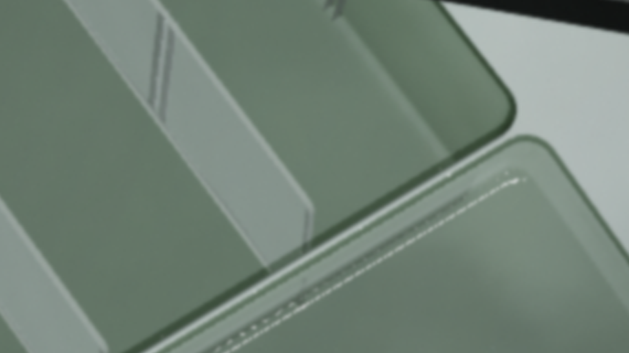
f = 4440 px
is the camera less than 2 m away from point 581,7 Yes
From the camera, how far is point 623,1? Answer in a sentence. I'd estimate 0.719 m.
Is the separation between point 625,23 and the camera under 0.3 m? No
